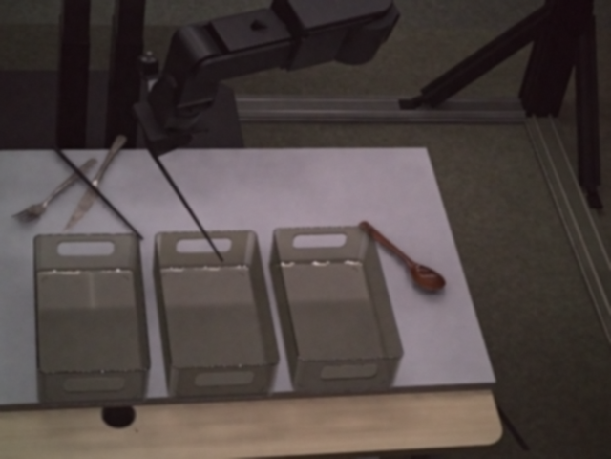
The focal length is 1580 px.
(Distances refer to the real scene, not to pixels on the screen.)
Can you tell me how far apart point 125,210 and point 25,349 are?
31.5 centimetres

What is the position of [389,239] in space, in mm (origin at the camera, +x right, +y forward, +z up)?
(131, 2481, -16)

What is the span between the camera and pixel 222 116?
320.2cm

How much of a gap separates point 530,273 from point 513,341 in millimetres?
208

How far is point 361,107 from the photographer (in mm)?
3652

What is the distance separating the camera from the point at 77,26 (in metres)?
2.733

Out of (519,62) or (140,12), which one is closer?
(140,12)

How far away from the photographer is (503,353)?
3204 millimetres

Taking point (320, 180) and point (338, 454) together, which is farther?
point (320, 180)

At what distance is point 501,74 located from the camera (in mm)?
3846

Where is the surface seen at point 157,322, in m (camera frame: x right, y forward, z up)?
(-0.216, 2.299, -0.135)

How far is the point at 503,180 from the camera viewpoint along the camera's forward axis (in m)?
3.574

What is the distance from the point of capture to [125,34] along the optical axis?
2.763 meters

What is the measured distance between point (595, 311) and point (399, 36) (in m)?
0.941

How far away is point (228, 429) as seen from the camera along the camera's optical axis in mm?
2205

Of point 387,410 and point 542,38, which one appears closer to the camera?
point 387,410

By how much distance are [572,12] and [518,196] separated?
0.424m

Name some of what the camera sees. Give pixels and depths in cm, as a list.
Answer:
- black chopstick [195, 219]: 228.7 cm
- silver knife [86, 202]: 244.7 cm
- silver fork [40, 207]: 242.5 cm
- smoky clear plastic bin [196, 302]: 233.1 cm
- brown wooden spoon [432, 277]: 242.5 cm
